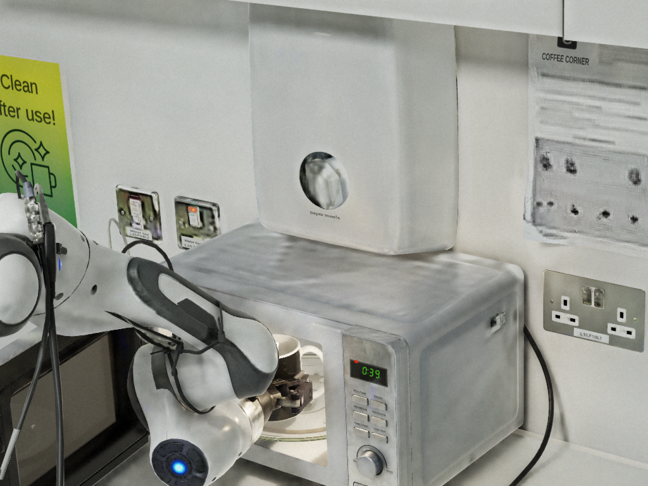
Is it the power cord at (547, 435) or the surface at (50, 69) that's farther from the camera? the surface at (50, 69)
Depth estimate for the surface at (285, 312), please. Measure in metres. 2.05 m
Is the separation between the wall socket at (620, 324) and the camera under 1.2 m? no
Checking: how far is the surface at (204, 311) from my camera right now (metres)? 1.83 m
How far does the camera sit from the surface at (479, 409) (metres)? 2.11 m
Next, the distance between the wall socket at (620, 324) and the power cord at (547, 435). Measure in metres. 0.18 m
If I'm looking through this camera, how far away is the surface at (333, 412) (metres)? 2.06 m
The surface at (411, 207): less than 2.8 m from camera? yes
